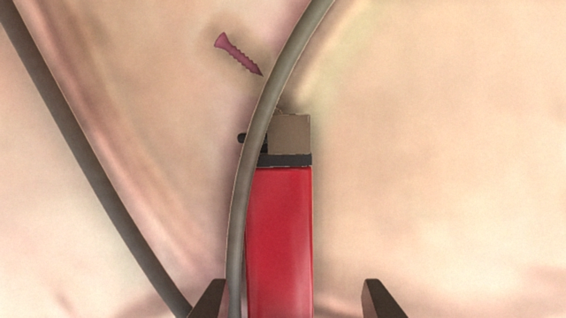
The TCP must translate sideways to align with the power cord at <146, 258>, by 47 mm to the left.
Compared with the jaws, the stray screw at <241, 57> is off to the left.
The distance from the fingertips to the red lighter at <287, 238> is 16 mm.
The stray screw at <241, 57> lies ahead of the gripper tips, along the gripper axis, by 44 mm.
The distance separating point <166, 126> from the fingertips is 70 mm.
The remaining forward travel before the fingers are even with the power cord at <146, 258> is 6 mm.
